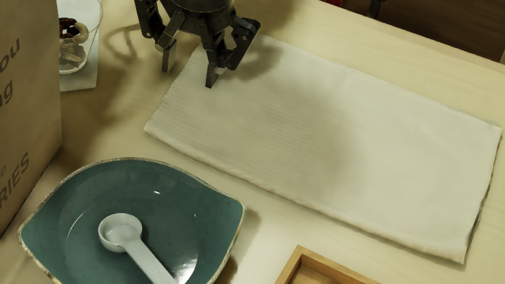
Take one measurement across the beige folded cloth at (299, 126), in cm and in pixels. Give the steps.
Actual size ~ 36.4 cm
Opposite edges: (174, 79), (484, 197)
Apparent size = sqrt((484 - 174)**2 + (197 - 79)**2) = 332 px
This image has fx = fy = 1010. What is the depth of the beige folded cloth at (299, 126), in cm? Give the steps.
Distance from the camera = focal length * actual size / apparent size = 1010 * 36.4 / 332 = 110.7 cm
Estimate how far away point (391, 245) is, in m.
1.03
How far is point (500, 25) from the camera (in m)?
2.52
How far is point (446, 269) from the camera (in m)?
1.02
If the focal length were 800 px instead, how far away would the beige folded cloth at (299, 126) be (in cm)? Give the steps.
Distance from the camera = focal length * actual size / apparent size = 800 * 36.4 / 332 = 87.7 cm
